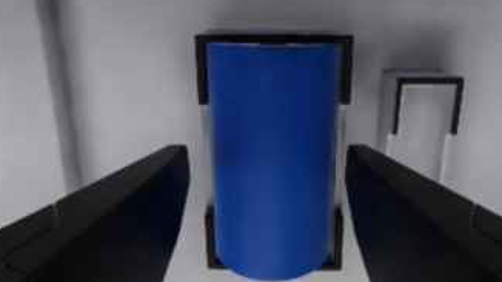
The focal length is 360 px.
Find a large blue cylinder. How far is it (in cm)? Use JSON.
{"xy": [268, 99], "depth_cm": 7.8}
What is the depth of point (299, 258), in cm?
9.0
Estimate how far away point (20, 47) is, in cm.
9.9
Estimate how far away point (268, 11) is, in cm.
10.5
